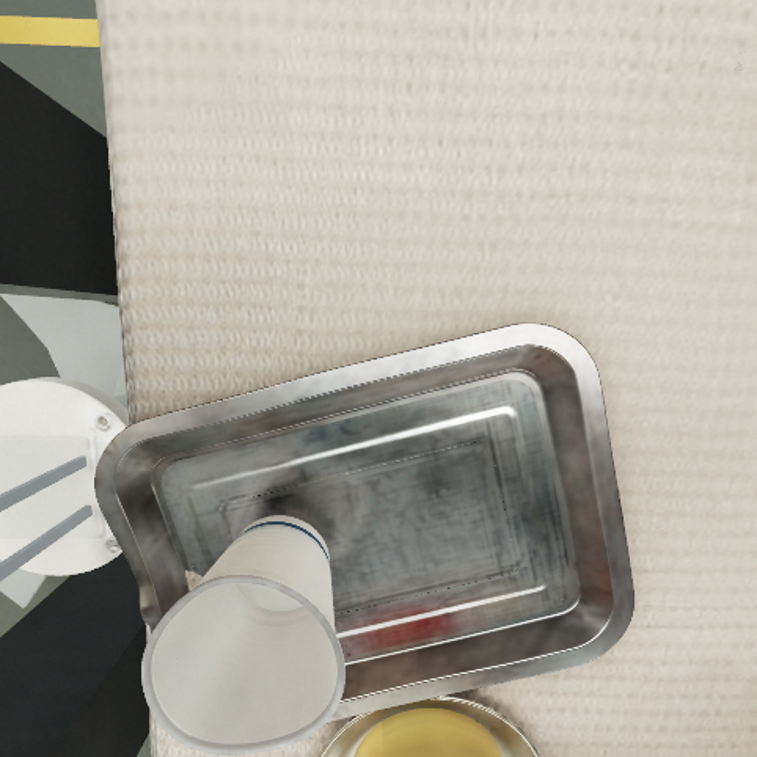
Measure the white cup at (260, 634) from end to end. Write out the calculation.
Actual size ~ 7.0 cm
Edge pixels: (144, 652), (334, 624)
Apparent size = sqrt((334 - 144)**2 + (652 - 624)**2) = 192 px
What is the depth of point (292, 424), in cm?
24.7
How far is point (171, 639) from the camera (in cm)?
19.4
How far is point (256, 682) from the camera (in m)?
0.214
